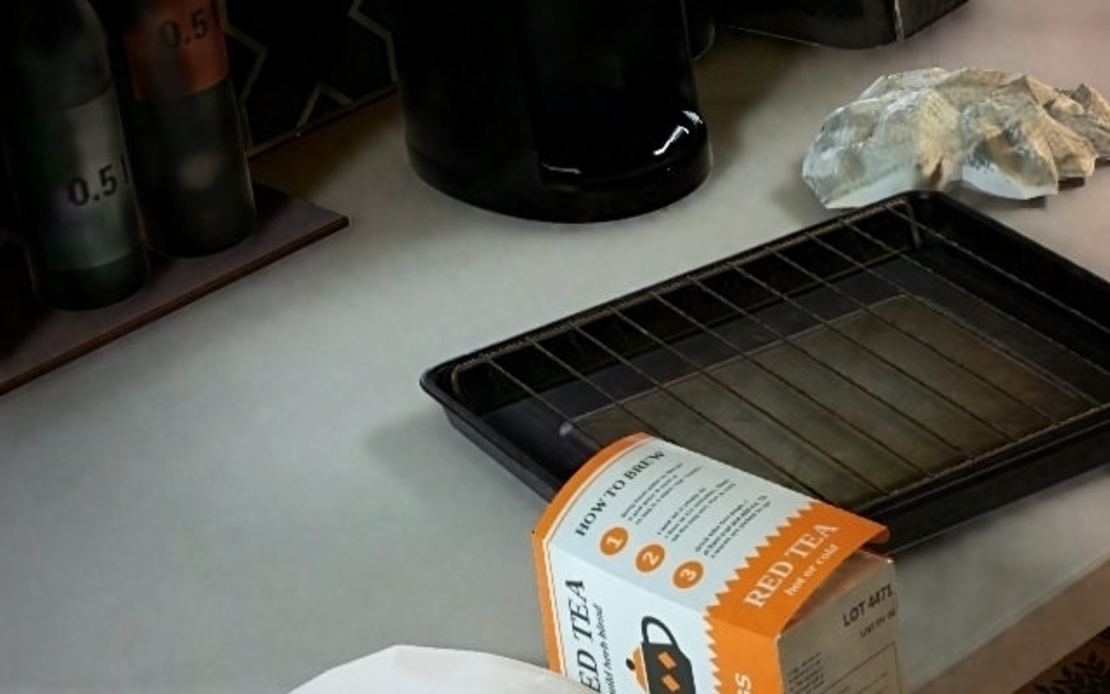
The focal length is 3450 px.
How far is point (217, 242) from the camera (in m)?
1.777
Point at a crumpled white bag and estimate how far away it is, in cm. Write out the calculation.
Pixel: (925, 110)
Edges: (952, 73), (958, 187)
Apparent size = sqrt((958 - 952)^2 + (187 - 73)^2) = 114 px
Actual size: about 5.8 cm
Depth = focal length * actual size / apparent size = 3450 * 5.8 / 114 = 175.5 cm
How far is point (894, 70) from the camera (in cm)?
189.8
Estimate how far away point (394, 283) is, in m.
1.741
